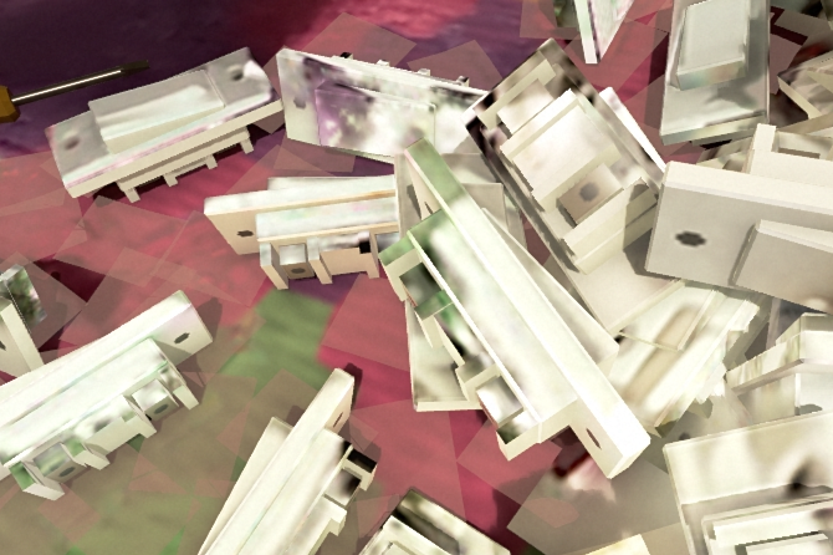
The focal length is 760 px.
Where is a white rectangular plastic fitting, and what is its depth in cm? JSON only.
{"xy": [231, 98], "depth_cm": 18.9}
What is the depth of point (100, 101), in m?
0.185
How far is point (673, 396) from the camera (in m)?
0.118
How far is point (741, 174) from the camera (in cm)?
9.8
